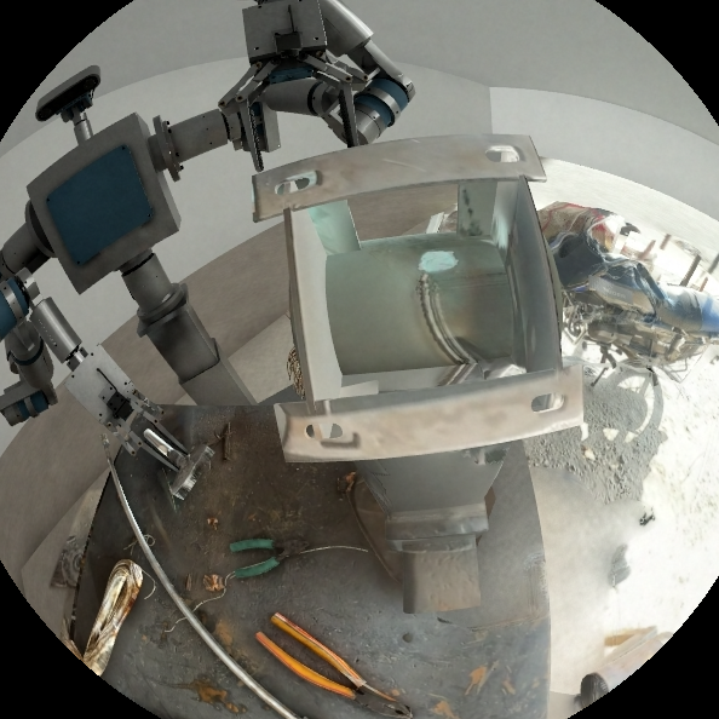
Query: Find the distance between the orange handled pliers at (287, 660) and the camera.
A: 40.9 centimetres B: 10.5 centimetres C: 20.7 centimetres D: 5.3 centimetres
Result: C
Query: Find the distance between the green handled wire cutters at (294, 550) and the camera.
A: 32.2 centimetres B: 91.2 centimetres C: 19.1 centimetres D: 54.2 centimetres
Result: A
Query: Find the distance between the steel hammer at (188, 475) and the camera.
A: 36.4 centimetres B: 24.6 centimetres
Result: A
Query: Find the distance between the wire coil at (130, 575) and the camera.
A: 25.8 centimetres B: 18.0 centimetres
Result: A
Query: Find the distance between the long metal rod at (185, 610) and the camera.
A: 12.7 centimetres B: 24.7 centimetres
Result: B
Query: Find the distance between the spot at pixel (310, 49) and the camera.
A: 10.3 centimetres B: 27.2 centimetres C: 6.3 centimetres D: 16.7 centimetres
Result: D
